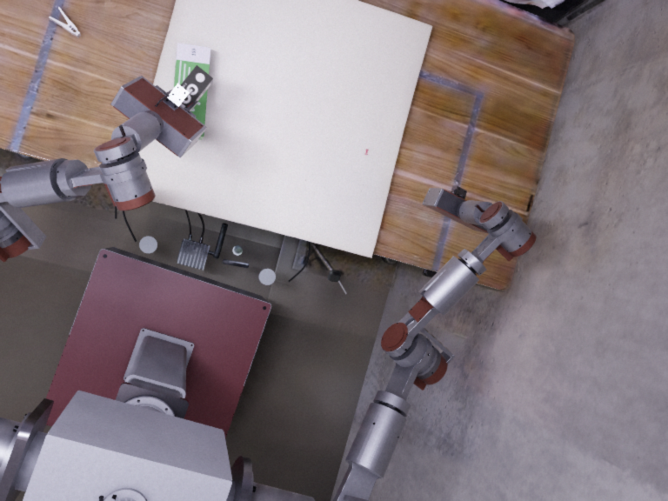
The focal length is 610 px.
The distance from the camera to the point at <440, 92> is 1.60 m.
Straight-line distance, the point at <524, 90> to the point at <649, 59>: 0.34 m.
The image puts the point at <388, 48> at a depth of 1.55 m.
